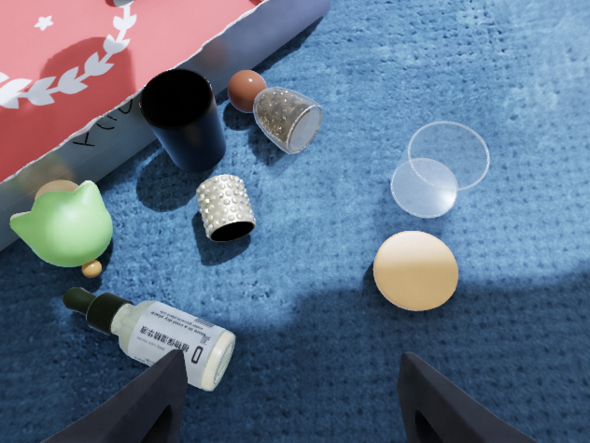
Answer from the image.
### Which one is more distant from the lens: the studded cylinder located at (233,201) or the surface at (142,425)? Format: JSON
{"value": "studded cylinder located at (233,201)"}

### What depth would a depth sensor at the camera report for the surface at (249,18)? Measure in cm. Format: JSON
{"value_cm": 20.3}

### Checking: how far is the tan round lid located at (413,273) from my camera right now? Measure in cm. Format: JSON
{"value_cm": 17.6}

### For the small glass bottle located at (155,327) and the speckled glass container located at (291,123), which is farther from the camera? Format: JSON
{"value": "speckled glass container"}

